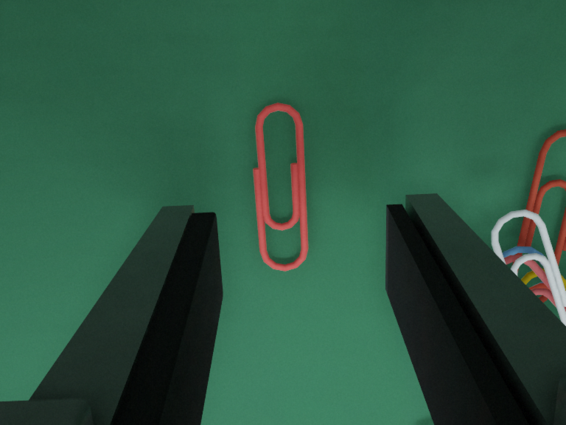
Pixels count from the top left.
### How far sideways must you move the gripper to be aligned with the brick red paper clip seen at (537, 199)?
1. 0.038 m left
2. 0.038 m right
2.

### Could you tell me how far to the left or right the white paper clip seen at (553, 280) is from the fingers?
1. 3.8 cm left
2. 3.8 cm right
2.

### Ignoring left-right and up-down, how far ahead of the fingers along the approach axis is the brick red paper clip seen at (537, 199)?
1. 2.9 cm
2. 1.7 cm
2.

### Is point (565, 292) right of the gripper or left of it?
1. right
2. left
1.

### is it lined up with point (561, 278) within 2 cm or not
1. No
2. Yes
1.

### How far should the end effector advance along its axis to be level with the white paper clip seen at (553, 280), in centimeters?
0.8 cm.

